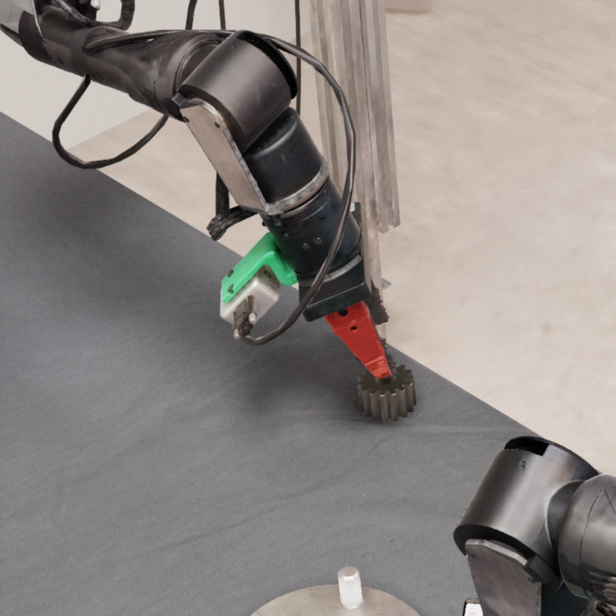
am i right that the gear at (395, 395) is further from camera than the spot at pixel (203, 227)
Return a boolean. Answer: False
am i right that the spot at pixel (554, 381) is further from camera than the spot at pixel (313, 611)
Return a boolean. Answer: True
am i right that the spot at pixel (70, 606) is further from camera than the spot at pixel (247, 220)
Return a boolean. Answer: False
